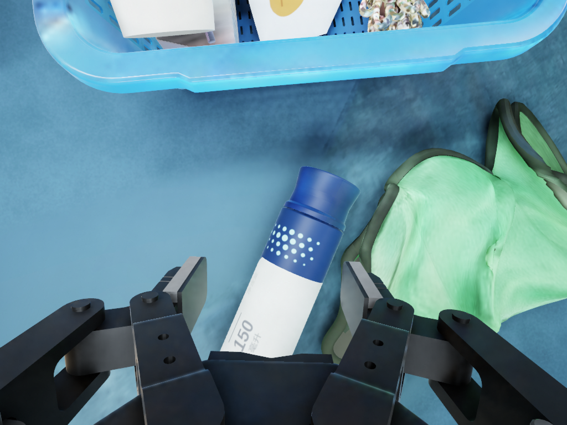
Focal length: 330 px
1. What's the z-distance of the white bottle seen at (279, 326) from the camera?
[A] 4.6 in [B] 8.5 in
[B] 8.5 in
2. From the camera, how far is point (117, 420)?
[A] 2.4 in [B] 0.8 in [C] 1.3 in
[A] 2.4 in
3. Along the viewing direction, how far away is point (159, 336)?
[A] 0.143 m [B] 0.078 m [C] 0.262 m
[B] 0.078 m
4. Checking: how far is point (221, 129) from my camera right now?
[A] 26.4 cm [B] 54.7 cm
[A] 26.4 cm
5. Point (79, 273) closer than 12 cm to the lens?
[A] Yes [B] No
[B] No
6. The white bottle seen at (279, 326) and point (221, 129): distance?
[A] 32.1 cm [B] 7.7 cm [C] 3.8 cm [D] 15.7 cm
[D] 15.7 cm
